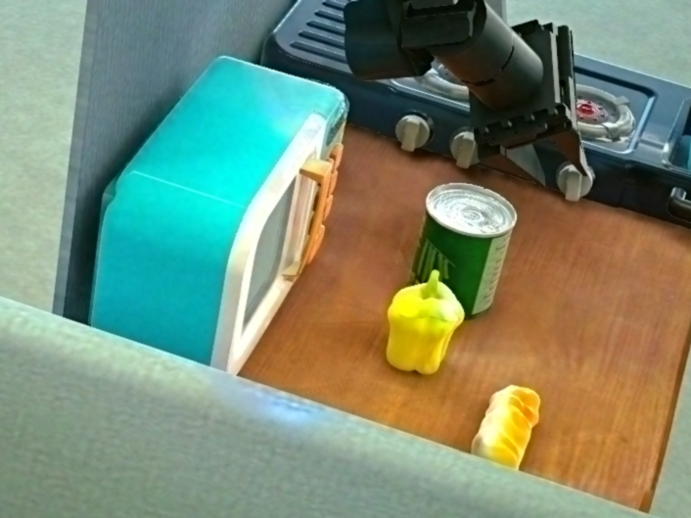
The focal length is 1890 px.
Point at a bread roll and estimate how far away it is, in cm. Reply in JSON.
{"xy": [491, 444], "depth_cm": 127.4}
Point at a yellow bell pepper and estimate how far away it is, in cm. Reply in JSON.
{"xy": [430, 317], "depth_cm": 134.0}
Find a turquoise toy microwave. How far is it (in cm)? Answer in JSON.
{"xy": [173, 287], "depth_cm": 126.2}
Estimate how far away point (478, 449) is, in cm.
127.8
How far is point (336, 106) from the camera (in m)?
1.364
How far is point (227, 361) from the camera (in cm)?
128.1
